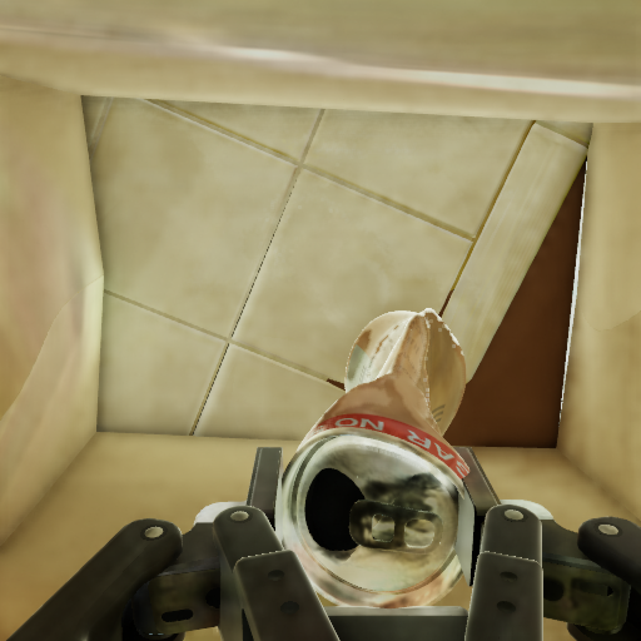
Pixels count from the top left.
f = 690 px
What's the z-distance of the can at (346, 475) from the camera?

about 182mm

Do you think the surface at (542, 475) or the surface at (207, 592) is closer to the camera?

the surface at (207, 592)

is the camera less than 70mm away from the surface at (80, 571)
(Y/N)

N

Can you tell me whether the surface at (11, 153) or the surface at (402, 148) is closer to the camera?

the surface at (11, 153)

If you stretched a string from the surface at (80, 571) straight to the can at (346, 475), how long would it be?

about 73mm

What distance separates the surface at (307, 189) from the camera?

about 396mm

